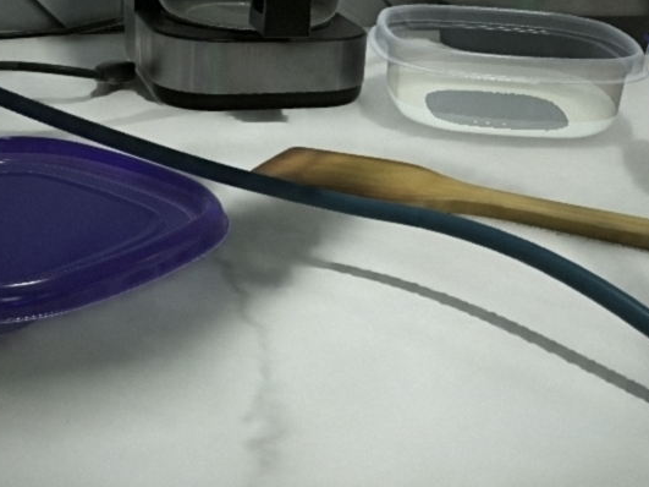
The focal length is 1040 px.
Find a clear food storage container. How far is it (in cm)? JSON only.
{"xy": [425, 70], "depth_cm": 59.9}
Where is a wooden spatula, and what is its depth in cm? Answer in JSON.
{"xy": [488, 202], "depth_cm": 49.5}
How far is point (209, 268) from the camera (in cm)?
42.4
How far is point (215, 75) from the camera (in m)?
0.630
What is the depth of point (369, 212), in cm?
41.6
